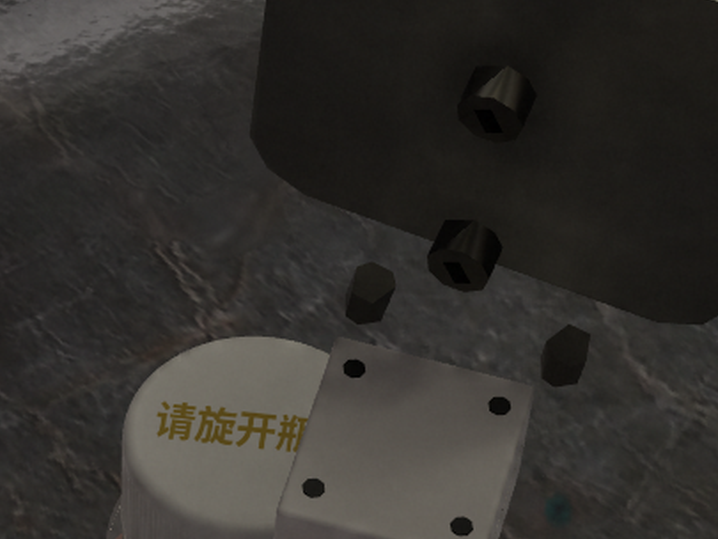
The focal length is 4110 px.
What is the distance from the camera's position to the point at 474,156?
0.319 m

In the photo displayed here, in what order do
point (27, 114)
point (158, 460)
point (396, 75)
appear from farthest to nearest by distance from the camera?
point (27, 114) > point (158, 460) > point (396, 75)

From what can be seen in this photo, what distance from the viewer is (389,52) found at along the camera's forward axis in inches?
12.28

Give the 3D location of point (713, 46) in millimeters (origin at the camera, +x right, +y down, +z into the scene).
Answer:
(26, -16, 297)

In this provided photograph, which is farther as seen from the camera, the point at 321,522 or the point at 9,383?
the point at 9,383

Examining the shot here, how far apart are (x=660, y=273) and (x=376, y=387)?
2.5cm

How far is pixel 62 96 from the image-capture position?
801mm

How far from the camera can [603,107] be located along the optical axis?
308mm

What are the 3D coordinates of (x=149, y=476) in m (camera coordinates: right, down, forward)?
(-0.023, 0.022, 0.445)

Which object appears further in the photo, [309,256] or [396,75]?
[309,256]

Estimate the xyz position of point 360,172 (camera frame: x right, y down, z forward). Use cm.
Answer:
(0.0, -0.8, 32.6)

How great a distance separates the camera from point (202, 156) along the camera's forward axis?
0.791 meters

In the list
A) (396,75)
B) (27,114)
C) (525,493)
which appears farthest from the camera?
(27,114)

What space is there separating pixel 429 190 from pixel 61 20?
497mm

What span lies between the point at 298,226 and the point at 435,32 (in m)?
0.472

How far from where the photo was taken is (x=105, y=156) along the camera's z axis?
790mm

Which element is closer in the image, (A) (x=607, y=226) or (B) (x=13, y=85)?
(A) (x=607, y=226)

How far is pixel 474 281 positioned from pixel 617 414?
437 mm

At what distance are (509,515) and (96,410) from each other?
0.255 feet

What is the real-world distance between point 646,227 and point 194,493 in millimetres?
135

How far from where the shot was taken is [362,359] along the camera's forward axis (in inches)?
13.00

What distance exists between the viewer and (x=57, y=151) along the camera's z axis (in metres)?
0.790

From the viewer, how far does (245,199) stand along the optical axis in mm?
783
